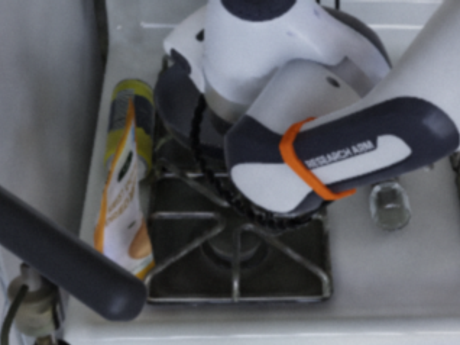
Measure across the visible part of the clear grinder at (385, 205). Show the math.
Physical size ≈ 4.4 cm
Edge pixels: (371, 209), (407, 200)
Size in pixels = sqrt((407 - 371)^2 + (209 - 200)^2) = 37 px
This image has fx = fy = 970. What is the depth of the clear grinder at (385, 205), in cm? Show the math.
Depth = focal length * physical size / size in pixels = 970 * 4.4 / 37 = 115.4 cm
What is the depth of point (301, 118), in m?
0.807
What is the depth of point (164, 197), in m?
1.217
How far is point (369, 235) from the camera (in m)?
1.188
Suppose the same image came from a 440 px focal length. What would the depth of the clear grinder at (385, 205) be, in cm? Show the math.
Depth = focal length * physical size / size in pixels = 440 * 4.4 / 37 = 52.3 cm
